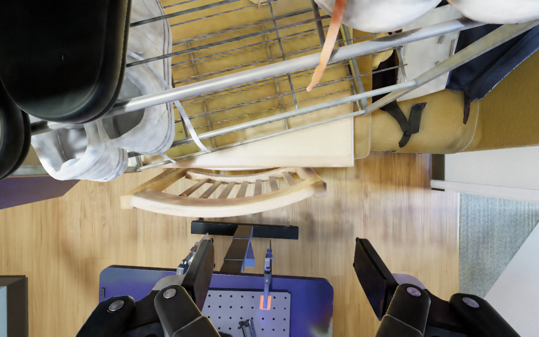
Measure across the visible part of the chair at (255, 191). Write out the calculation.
Physical span ≈ 45.5 cm
Edge pixels: (123, 193), (327, 191)
Apparent span = √((327 − 123)² + (193 − 191)²) = 204 px
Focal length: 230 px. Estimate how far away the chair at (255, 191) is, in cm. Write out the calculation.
Depth = focal length × physical span / apparent span = 230 × 45.5 / 204 = 51.3 cm
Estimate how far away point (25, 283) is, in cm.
132.8
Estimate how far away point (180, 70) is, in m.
0.600
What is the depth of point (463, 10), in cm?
17.3
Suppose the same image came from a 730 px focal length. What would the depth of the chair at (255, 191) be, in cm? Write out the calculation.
Depth = focal length × physical span / apparent span = 730 × 45.5 / 204 = 162.8 cm
